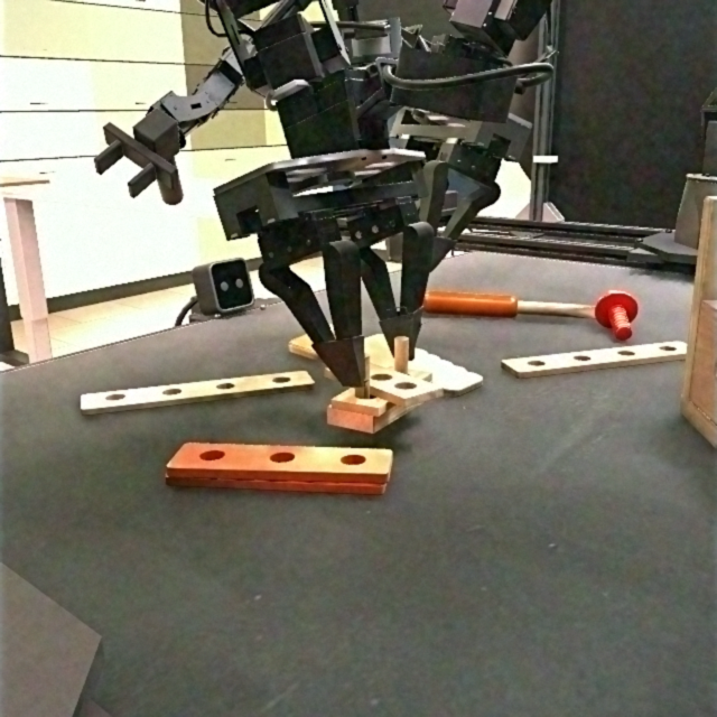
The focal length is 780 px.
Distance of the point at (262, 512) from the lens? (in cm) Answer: ~36 centimetres
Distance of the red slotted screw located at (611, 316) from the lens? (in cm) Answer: ~63 centimetres
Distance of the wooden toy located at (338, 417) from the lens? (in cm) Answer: ~42 centimetres
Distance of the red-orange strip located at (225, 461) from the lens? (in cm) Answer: ~39 centimetres
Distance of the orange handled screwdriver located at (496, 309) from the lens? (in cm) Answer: ~68 centimetres
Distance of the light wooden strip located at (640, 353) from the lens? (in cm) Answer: ~57 centimetres
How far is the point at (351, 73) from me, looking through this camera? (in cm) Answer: ~40 centimetres
